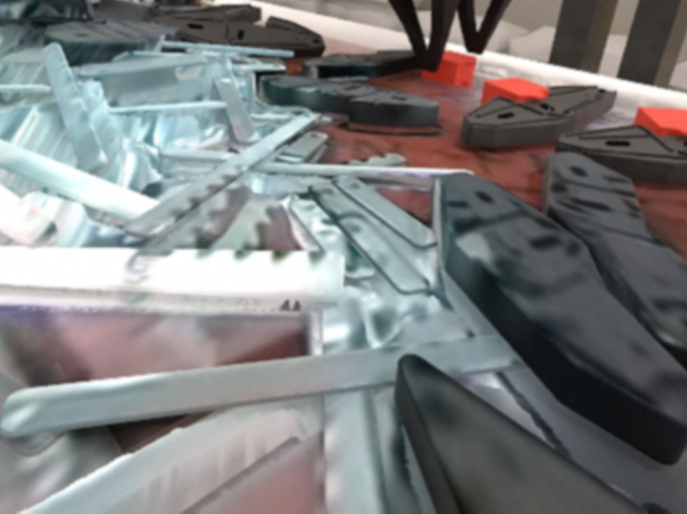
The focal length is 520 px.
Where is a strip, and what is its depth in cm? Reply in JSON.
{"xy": [71, 414], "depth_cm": 9.9}
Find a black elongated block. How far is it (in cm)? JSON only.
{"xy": [496, 256], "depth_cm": 14.3}
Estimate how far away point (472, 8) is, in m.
0.391
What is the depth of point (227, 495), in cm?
9.3
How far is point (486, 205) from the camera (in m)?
0.173
